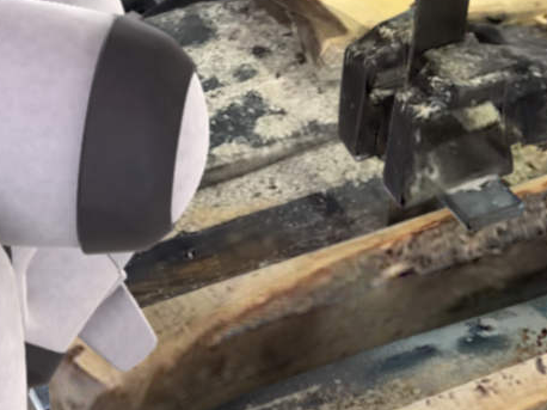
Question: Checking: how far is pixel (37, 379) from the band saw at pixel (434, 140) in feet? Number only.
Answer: 1.5

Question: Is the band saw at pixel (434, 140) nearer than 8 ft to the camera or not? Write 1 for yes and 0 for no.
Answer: 1

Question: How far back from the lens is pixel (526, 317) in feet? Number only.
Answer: 5.0

